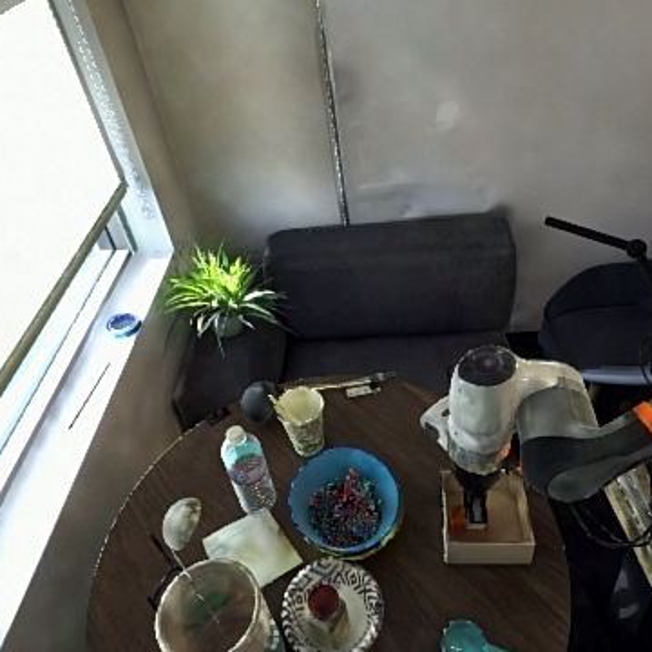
The width across the blue bowl at pixel 377,475 works out to 6.9 in.
Comparing how far the plastic water bottle at pixel 252,500 and the blue measuring spoon are from the camera, the farther is the plastic water bottle.
In this image, the depth of the potted plant is roughly 74.3 in.
